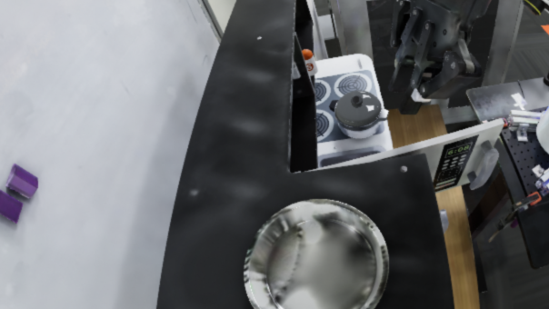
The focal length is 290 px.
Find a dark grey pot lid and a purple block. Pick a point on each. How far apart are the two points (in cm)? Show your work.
Dark grey pot lid: pixel (358, 114), depth ≈ 70.6 cm
Purple block: pixel (11, 205), depth ≈ 27.1 cm
Difference in the image plane ≈ 58.7 cm
Depth difference = 70.6 − 27.1 = 43.5 cm
Distance = √(difference in the image plane² + depth difference²) = √(58.7² + 43.5²) = 73.1 cm
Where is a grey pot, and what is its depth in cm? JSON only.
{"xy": [350, 132], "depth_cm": 73.7}
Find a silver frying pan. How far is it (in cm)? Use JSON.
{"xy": [345, 269], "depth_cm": 23.4}
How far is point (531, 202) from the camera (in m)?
0.561
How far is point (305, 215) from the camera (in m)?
0.265
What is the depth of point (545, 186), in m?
0.548
